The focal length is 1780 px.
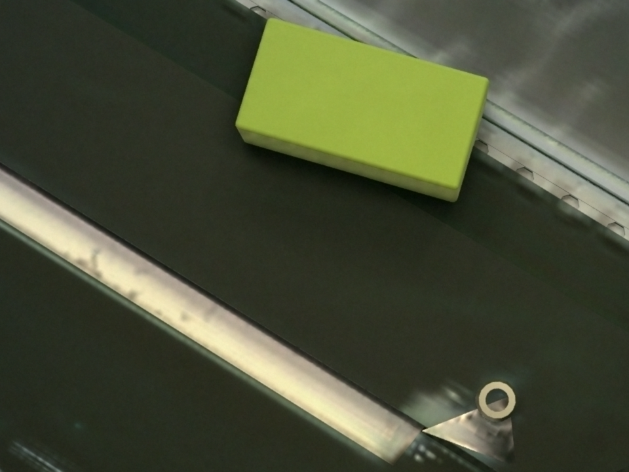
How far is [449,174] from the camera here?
37.2cm

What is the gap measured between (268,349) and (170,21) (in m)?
0.076

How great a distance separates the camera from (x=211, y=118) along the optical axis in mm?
394

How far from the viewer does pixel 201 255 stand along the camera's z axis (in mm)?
390

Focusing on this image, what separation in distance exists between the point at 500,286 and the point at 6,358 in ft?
0.361

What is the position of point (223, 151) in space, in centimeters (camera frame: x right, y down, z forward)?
(-2.0, -1.9, 39.3)

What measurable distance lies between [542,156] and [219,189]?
0.072 m

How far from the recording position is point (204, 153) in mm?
393

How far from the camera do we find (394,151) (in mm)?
373

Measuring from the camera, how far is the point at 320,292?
15.25 inches

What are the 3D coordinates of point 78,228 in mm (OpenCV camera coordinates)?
(-53, -2, 398)

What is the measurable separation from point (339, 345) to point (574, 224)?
5.8 cm

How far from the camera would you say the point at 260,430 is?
389mm

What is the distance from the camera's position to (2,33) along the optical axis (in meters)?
0.400

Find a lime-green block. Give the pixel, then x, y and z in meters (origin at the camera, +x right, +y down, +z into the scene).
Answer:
(410, 115), at (0.020, -0.025, 0.374)
